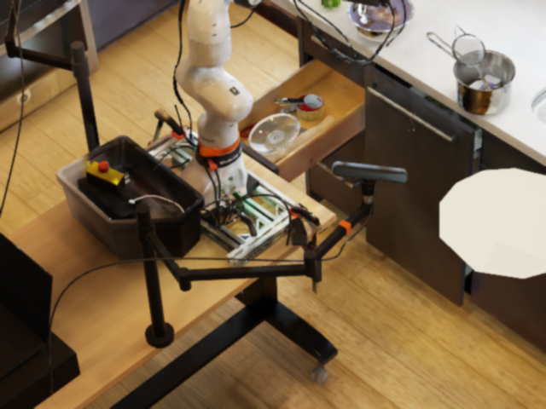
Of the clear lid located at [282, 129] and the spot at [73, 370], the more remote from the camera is the clear lid located at [282, 129].
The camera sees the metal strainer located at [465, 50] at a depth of 3.87 m.
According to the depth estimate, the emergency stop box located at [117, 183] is 3.77 m from the camera.
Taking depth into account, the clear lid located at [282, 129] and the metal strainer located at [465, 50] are 0.68 m apart.
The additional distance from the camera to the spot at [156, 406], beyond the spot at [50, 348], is 0.92 m.
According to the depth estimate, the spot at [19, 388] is 3.39 m from the camera.
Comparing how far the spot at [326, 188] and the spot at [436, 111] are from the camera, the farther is the spot at [326, 188].
